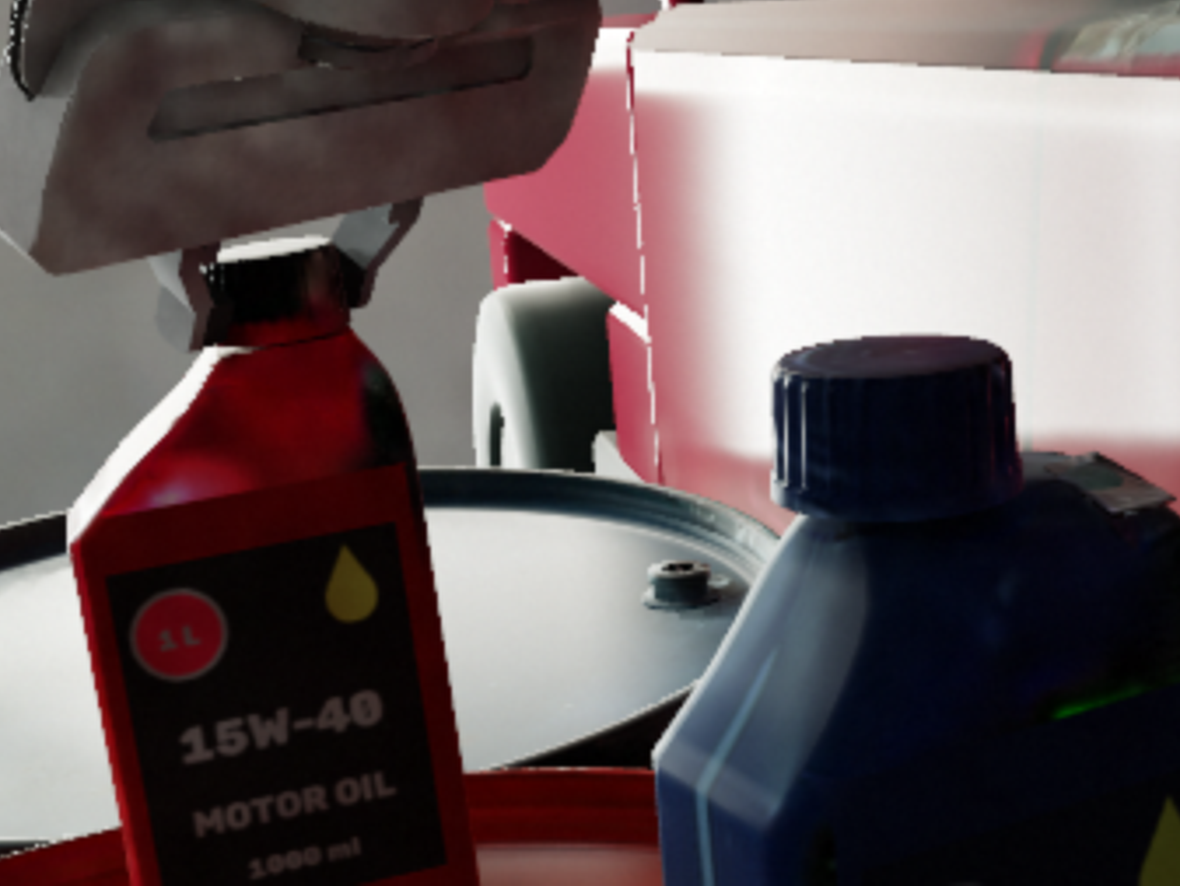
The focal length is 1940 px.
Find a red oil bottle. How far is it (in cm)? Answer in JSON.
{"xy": [306, 733], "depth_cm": 60.3}
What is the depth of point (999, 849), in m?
0.360
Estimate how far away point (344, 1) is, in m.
0.508
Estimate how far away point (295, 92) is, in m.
0.541
